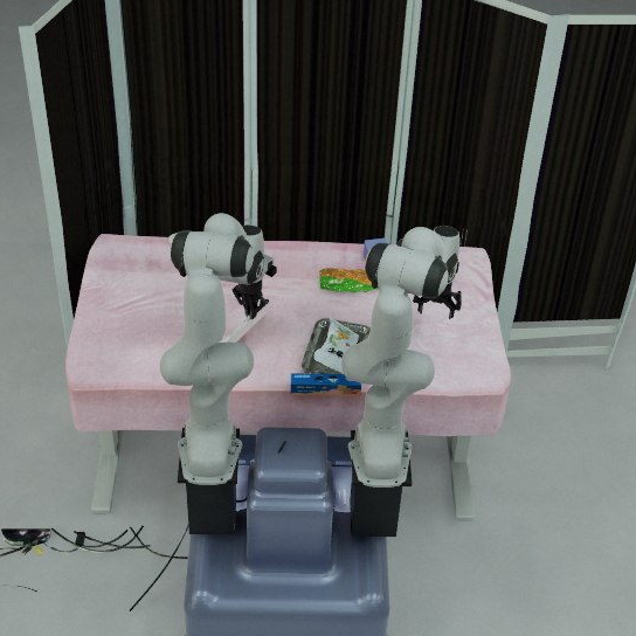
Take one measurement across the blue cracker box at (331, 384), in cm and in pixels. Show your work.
Actual size ≈ 21.7 cm
Endpoints: (290, 383), (361, 385)
Size in pixels = √((361 − 290)² + (385 − 383)²) = 71 px
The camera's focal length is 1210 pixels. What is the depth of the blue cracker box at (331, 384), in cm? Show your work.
Distance from the camera = focal length × actual size ÷ size in pixels = 1210 × 21.7 ÷ 71 = 369.8 cm
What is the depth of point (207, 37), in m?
4.057
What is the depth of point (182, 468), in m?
3.458
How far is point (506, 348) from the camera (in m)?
4.759
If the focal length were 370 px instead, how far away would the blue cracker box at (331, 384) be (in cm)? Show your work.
Distance from the camera = focal length × actual size ÷ size in pixels = 370 × 21.7 ÷ 71 = 113.1 cm
